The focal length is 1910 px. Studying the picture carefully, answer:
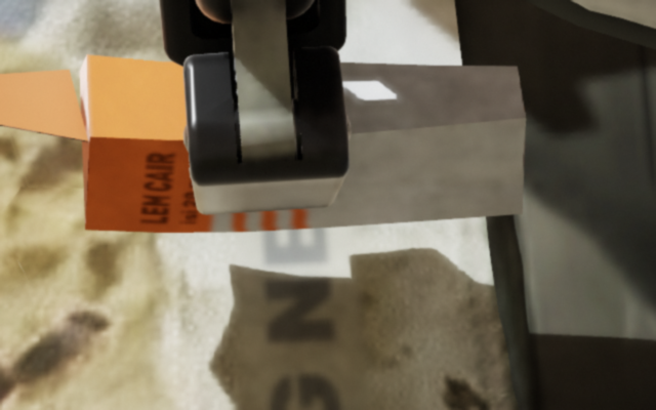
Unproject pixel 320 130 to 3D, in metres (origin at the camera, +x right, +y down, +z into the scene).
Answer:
(-0.001, -0.012, 0.319)

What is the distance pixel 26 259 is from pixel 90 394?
0.124ft

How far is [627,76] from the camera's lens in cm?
50.6

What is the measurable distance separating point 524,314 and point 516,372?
0.053ft

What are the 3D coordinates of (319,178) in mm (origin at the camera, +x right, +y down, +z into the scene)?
(-1, -4, 324)

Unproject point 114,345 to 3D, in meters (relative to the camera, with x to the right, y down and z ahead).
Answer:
(-0.050, 0.033, 0.451)

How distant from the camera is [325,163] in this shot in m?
0.320

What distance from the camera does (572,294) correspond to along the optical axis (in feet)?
1.548

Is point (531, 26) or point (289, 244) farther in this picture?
point (531, 26)

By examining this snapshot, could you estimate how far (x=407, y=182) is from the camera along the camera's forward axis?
1.363ft

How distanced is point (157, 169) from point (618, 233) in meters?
0.132

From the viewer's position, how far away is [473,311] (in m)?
0.458

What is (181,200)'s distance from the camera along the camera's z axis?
0.416 meters

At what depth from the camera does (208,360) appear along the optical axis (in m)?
0.450

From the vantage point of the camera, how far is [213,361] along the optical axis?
450 millimetres

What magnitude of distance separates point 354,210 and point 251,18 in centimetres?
10.6

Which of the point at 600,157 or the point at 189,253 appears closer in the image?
the point at 189,253

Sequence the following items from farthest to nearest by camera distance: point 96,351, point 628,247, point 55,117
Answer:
point 628,247
point 96,351
point 55,117

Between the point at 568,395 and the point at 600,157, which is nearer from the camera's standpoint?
the point at 568,395

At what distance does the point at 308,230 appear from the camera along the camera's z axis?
46.6 cm

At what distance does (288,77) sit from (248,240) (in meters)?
0.147

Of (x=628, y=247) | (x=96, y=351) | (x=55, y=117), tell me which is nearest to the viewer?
(x=55, y=117)

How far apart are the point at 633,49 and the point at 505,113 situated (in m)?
0.115
